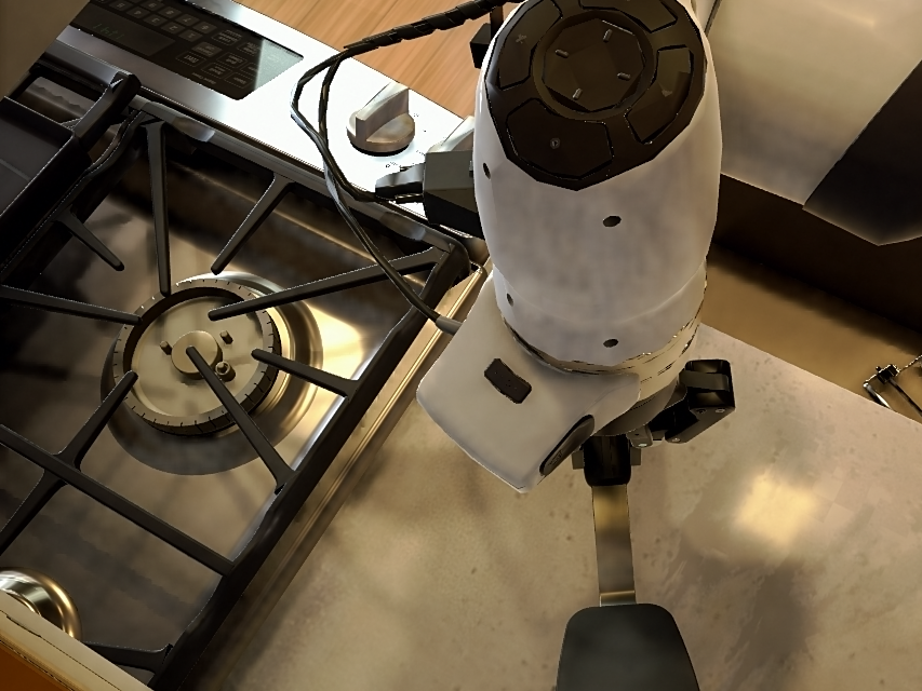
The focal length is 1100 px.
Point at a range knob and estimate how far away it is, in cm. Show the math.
Location: (378, 123)
Edge pixels: (356, 149), (409, 105)
Span in pixels = √((409 - 356)² + (149 - 105)²) = 69 px
True span ≈ 5.5 cm
Distance from the camera = focal length × true span / span in pixels = 1100 × 5.5 / 69 = 87.7 cm
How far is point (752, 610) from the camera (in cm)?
67.2
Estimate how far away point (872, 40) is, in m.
0.376
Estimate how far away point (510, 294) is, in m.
0.430
